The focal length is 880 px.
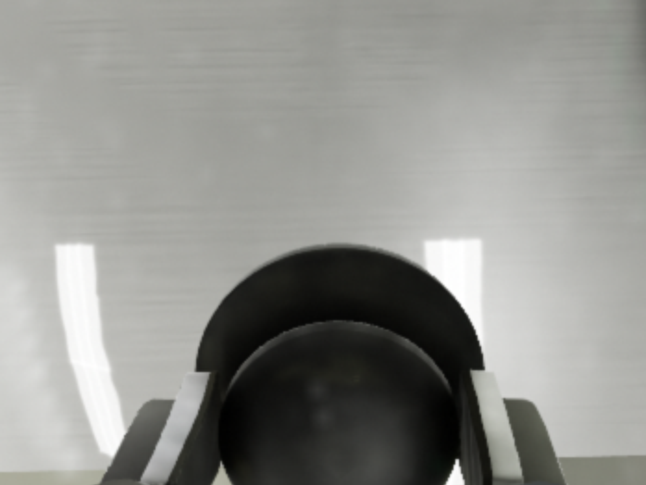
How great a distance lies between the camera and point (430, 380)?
0.157 m

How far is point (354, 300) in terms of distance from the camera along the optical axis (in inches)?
6.75

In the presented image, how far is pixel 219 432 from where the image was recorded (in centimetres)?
16.3

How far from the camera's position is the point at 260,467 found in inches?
6.32
